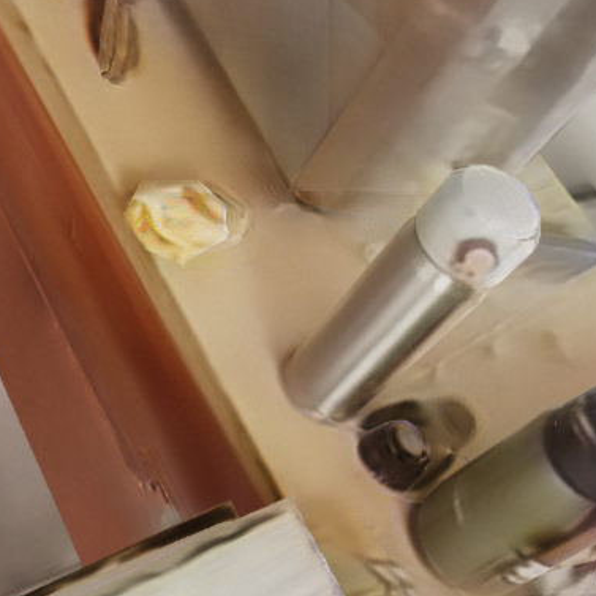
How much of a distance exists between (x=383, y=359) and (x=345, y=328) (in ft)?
0.105

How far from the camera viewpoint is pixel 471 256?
50.8cm

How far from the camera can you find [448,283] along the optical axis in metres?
0.531

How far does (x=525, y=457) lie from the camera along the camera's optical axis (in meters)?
0.545

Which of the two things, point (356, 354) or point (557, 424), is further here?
point (356, 354)

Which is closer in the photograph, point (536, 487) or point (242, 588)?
point (242, 588)

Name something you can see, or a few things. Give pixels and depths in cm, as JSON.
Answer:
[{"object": "thin brown stick", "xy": [109, 56], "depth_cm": 73.9}, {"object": "crumpled paper wad", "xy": [168, 209], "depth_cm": 66.2}, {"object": "small dark cylinder", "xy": [408, 449], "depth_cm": 63.7}, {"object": "steel flask", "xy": [408, 315], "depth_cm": 55.5}]

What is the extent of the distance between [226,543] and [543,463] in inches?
7.39

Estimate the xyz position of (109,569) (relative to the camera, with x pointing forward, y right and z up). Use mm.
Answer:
(491, -100, -145)

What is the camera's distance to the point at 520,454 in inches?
21.66

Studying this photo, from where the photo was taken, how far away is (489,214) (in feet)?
1.653

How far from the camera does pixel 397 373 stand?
0.613 meters

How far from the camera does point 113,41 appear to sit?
2.463 feet

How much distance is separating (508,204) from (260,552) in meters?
0.242

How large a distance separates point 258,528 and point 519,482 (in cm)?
15.8

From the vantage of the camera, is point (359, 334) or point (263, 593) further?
point (359, 334)

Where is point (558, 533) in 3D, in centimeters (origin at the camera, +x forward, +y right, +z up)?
(54.0, 15.5, -13.9)

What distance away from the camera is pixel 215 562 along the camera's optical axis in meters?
0.502
